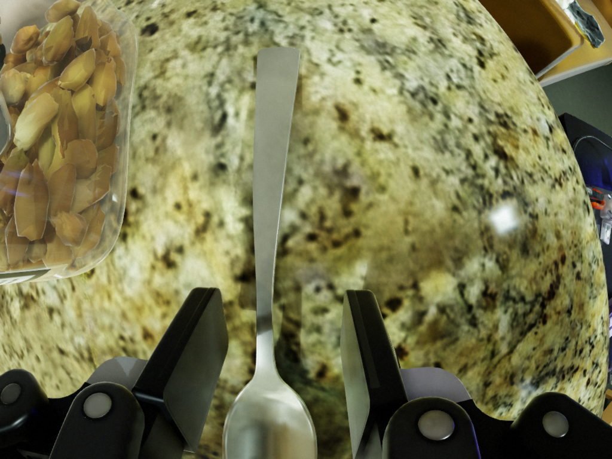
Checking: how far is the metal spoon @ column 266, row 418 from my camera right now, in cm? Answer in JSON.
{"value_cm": 8.2}
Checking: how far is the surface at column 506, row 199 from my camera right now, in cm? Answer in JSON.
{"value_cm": 8.7}
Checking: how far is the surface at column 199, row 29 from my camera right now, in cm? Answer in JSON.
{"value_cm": 9.0}
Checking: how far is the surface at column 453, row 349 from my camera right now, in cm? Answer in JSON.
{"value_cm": 8.5}
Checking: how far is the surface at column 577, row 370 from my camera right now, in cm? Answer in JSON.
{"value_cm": 8.4}
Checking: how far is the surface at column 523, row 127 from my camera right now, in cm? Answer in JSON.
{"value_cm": 8.8}
